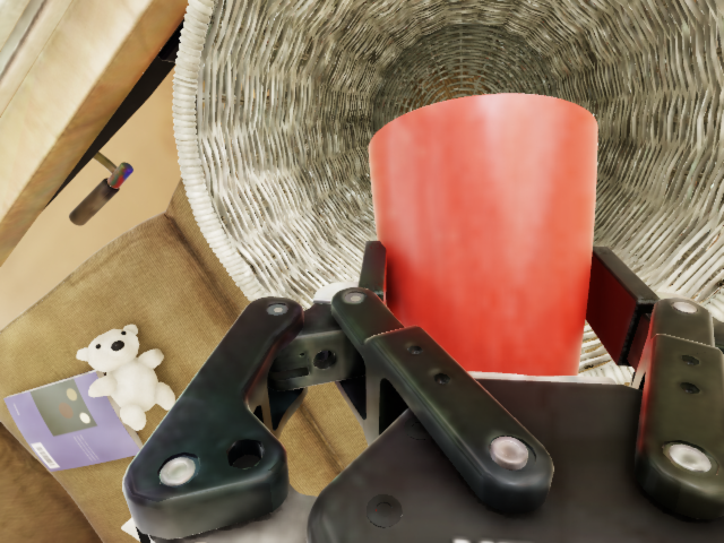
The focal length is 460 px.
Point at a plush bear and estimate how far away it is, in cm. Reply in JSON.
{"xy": [120, 347], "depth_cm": 60.4}
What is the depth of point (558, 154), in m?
0.128
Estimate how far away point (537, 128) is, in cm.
12.6
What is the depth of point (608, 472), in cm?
7.2
